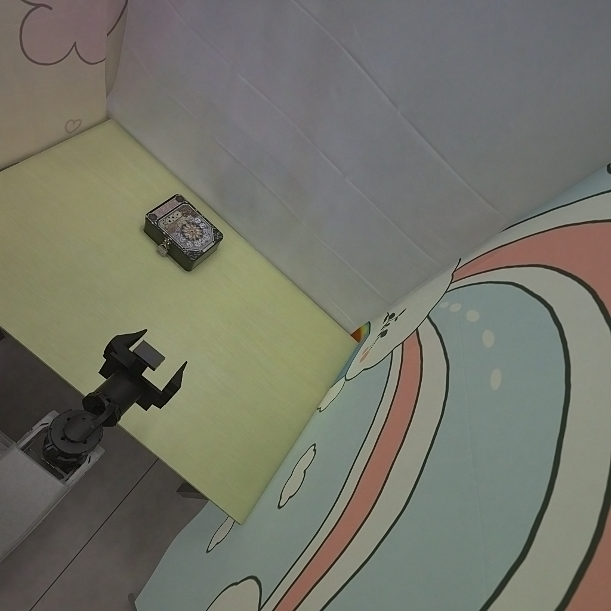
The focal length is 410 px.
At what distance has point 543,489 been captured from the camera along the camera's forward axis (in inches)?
14.41

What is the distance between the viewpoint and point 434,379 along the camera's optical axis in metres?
0.66

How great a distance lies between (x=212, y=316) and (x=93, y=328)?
282 mm

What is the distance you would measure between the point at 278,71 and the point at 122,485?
4.741 feet

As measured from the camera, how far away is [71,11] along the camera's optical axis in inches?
32.38

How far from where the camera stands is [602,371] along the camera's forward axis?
0.40 m

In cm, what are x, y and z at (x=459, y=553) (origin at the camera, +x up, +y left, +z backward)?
(-24.1, -14.9, -39.4)

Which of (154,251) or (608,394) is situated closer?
(608,394)

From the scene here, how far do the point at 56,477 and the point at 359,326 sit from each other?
854mm

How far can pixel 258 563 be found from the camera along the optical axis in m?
0.72

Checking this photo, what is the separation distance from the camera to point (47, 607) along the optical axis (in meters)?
1.27

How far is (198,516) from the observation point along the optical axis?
4.340 feet

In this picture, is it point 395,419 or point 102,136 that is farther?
point 102,136

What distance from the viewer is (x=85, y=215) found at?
103.5 centimetres

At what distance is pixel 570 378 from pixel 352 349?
82.6 centimetres

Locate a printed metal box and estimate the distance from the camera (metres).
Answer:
(182, 239), 1.051 metres

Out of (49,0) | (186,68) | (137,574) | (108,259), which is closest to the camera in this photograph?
(49,0)

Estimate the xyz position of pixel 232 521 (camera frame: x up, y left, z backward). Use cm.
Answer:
(-53.8, 18.2, -100.8)
